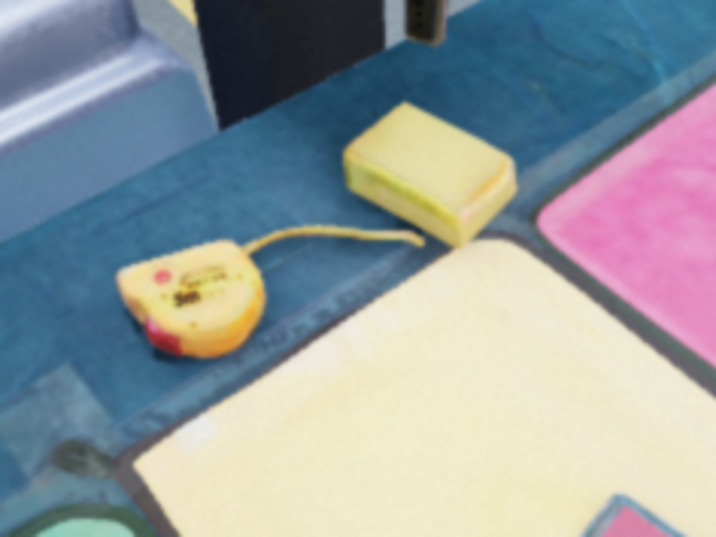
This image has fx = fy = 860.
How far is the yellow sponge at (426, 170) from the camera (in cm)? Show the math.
Physical span ≈ 10.6 cm
Edges: (361, 135), (500, 211)
Apparent span = √((500 − 361)² + (211 − 135)²) = 158 px
Distance = focal length × physical span ÷ apparent span = 860 × 10.6 ÷ 158 = 57.7 cm
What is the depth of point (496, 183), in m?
0.553
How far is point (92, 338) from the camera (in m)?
0.517
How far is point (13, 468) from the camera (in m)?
0.464
